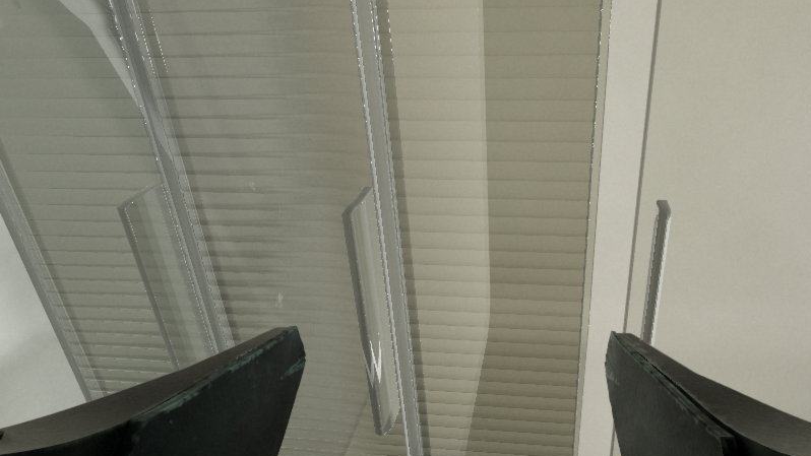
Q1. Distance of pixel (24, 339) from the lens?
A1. Roughly 16.4 centimetres from the viewpoint.

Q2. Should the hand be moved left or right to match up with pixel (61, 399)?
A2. That's left.

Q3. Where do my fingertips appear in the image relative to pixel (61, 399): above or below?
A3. The fingertips appear above pixel (61, 399) in the image.

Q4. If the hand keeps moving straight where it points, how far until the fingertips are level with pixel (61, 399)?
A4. I'd say 0.6 centimetres.

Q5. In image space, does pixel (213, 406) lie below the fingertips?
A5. Yes.

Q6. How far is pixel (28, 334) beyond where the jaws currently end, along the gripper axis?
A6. Around 1.4 centimetres forward.

